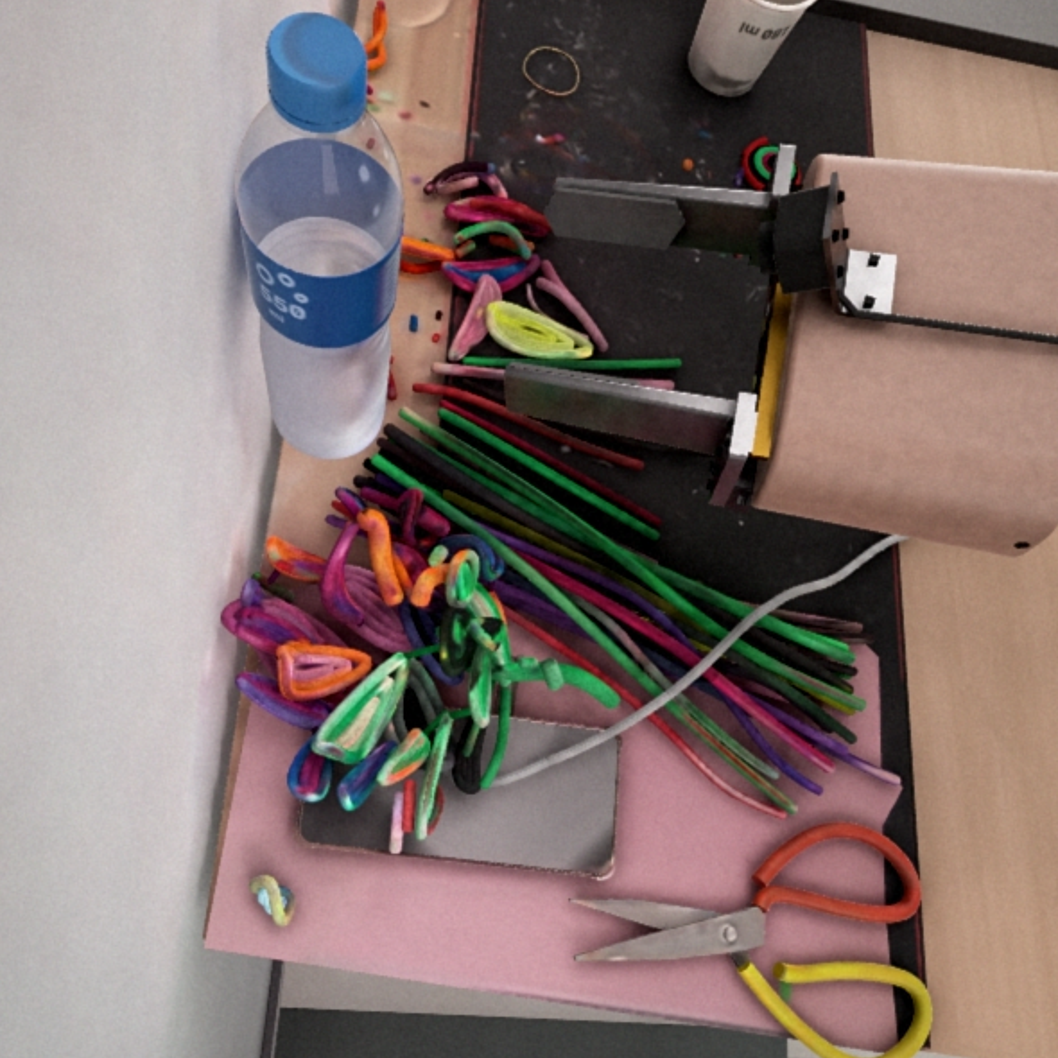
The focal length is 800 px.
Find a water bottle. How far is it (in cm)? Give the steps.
Position in the image: (334, 275)
Endpoints: (247, 273), (398, 273)
Apparent size = 398 - 247 = 151 px
Real size ~ 6.0 cm
Distance from the camera = focal length * real size / apparent size = 800 * 6.0 / 151 = 31.8 cm
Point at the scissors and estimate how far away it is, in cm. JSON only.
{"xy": [741, 936], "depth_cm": 41.0}
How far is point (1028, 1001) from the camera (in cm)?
43.8
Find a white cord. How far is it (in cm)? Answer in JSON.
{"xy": [827, 583], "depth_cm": 43.6}
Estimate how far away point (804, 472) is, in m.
0.276
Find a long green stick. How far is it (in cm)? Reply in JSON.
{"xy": [558, 596], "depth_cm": 41.2}
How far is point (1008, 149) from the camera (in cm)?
59.8
